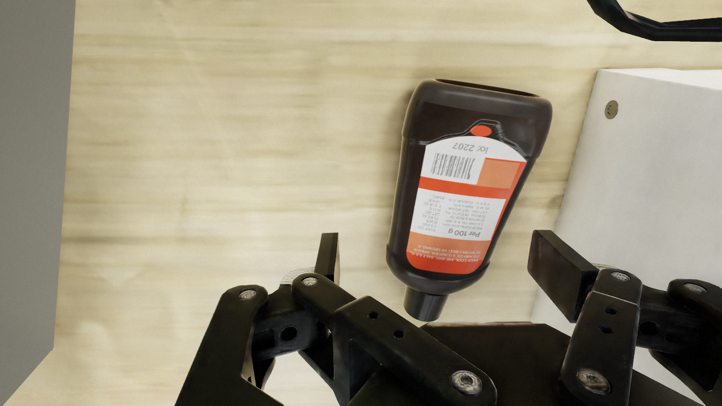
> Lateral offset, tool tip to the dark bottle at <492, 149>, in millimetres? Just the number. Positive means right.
38
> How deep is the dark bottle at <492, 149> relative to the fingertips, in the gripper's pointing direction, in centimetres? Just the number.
3
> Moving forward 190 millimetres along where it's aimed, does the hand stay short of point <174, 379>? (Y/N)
N
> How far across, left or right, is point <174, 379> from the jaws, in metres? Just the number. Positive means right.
-0.20
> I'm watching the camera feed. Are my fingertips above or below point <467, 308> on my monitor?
above
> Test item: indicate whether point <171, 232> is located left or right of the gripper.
left
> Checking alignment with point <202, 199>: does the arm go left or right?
left
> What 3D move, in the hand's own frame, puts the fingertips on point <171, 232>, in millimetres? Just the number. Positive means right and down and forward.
-165, 29, 71
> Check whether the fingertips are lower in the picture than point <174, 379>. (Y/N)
N
